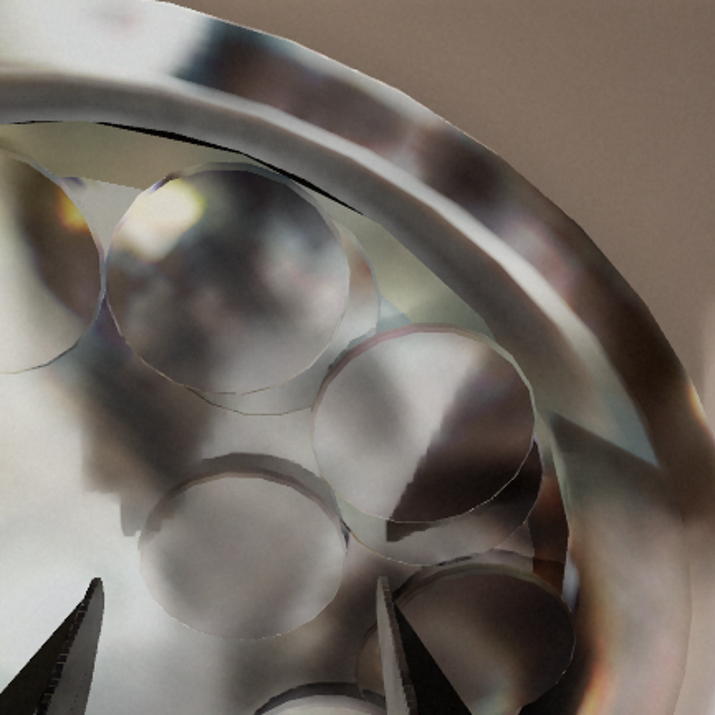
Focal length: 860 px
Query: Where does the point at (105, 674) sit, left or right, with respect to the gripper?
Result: left
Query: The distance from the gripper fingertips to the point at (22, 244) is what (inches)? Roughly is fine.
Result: 2 inches
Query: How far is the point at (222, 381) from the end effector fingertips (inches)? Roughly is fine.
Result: 1 inch
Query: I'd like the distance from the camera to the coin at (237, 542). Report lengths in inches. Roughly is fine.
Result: 4 inches
